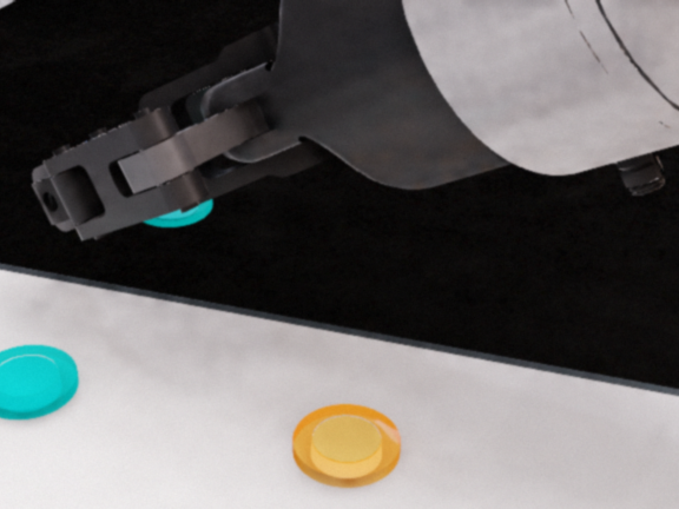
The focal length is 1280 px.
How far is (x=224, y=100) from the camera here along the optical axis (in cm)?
32.3

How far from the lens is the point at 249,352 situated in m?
0.375

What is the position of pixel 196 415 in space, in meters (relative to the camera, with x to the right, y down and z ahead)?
(-0.039, 0.044, 0.352)

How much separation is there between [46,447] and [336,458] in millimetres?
78

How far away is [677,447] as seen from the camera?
34.4 cm

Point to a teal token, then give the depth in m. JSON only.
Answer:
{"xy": [19, 392], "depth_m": 0.348}

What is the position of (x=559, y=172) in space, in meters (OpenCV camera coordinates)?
(0.051, -0.019, 0.296)

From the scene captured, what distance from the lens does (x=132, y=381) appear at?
0.363 meters

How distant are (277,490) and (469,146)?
0.334 feet

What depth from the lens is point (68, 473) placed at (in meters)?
0.332

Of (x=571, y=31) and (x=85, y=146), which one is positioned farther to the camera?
(x=85, y=146)

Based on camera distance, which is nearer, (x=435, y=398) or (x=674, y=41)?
(x=674, y=41)

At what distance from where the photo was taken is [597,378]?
36.7cm

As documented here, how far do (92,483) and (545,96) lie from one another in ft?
0.507

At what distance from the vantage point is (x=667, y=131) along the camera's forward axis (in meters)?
0.266

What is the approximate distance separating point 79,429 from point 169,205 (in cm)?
7.4

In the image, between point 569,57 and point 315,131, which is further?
point 315,131

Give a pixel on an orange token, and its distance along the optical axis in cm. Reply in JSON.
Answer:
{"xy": [374, 456], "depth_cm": 32.9}

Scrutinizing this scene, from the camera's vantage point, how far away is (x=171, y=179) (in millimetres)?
311
